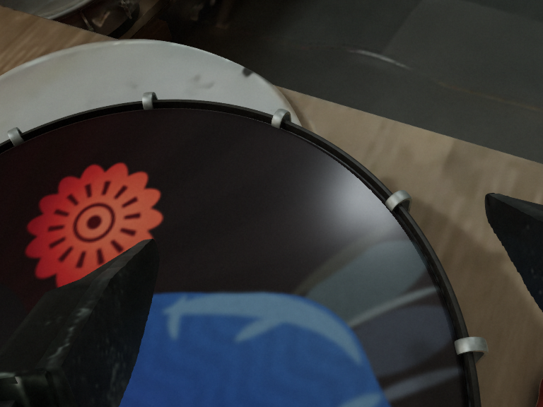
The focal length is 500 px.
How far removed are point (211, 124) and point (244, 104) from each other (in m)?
0.13

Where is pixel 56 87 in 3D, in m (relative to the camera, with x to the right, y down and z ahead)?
(-0.194, -0.104, 0.451)

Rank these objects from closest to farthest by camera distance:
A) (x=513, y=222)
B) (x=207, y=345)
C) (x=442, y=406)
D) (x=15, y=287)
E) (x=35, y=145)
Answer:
(x=513, y=222)
(x=442, y=406)
(x=207, y=345)
(x=15, y=287)
(x=35, y=145)

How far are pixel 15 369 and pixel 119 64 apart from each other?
0.42 m

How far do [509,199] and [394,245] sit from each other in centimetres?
12.3

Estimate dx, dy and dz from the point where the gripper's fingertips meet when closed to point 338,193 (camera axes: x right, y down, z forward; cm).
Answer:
(2.2, -0.9, 11.8)

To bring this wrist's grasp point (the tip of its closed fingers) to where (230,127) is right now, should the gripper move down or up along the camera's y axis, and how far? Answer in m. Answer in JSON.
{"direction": "up", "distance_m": 0.048}

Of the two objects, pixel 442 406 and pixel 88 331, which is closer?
pixel 88 331

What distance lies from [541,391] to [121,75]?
0.40m

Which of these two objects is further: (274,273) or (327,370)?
(274,273)

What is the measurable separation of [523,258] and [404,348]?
0.12m

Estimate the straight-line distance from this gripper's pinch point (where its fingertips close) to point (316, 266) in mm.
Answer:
102

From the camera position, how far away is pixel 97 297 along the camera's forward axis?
3.72 inches

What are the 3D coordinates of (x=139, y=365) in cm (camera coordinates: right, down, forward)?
(-5.8, 7.2, 22.2)

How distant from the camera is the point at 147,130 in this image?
0.971 feet

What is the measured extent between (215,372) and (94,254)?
0.09 metres

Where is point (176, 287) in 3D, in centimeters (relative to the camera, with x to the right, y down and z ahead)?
(-4.6, 4.0, 24.0)

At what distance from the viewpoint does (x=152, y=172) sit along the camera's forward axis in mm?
279

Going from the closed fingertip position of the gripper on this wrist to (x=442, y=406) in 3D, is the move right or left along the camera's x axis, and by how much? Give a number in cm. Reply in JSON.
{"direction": "right", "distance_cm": 5.6}

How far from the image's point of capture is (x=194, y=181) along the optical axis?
0.894 feet

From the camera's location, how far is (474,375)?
0.667ft

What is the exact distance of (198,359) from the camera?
0.724ft

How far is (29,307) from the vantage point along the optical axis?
0.797 feet

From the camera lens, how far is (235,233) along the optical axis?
0.828ft

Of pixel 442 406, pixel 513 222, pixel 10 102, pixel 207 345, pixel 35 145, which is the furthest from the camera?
pixel 10 102

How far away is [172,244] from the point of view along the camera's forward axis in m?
0.25
